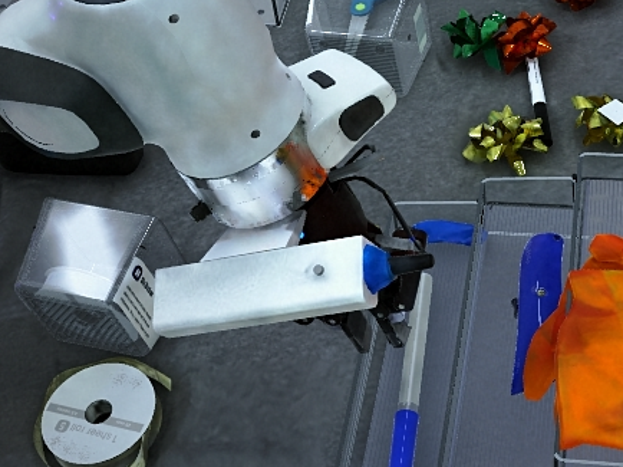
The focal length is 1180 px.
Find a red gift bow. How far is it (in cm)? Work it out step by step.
Location: (513, 40)
Edges: (500, 50), (551, 21)
Size in the image = sqrt((551 - 500)^2 + (50 - 21)^2) = 59 px
Actual size: about 5.7 cm
Distance = focal length * actual size / size in the image = 1180 * 5.7 / 59 = 114.0 cm
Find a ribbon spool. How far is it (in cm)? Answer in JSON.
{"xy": [79, 438], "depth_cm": 84.4}
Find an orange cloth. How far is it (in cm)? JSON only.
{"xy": [597, 364], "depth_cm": 73.4}
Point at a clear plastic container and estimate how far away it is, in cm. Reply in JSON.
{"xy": [102, 306], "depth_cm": 84.5}
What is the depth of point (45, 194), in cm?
102.7
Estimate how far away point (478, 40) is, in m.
1.101
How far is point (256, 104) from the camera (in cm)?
64.6
